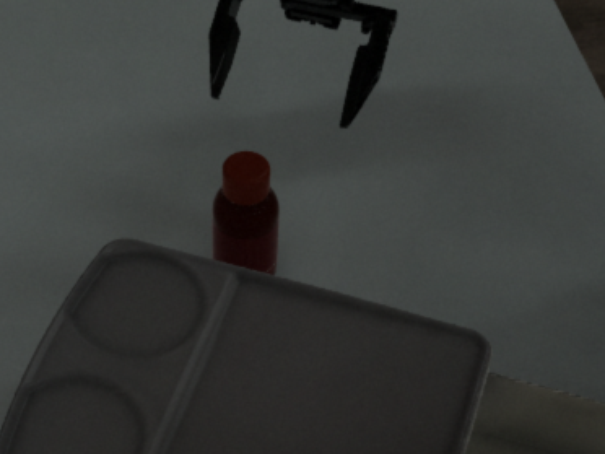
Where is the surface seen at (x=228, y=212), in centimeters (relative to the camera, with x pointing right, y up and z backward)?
(-4.7, 0.9, -103.9)

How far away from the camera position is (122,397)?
930mm

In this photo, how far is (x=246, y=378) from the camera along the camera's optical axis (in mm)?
944

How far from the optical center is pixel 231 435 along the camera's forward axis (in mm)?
917

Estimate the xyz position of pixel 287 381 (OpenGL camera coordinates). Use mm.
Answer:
(-9, -89, -944)

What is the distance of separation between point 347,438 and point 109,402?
0.136 m

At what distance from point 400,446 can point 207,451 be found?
108 millimetres

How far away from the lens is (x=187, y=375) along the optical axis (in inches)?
37.00

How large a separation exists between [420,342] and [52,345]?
0.215 metres

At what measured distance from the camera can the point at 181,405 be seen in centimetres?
92.8

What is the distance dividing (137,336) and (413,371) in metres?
0.163

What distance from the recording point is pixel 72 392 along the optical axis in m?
0.930

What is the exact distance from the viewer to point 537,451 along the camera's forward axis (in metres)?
1.000

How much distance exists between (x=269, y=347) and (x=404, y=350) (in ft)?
0.259

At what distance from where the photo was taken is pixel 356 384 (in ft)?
3.097

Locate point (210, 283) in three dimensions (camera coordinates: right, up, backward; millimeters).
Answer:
(-55, -34, -985)

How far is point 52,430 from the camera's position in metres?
0.913
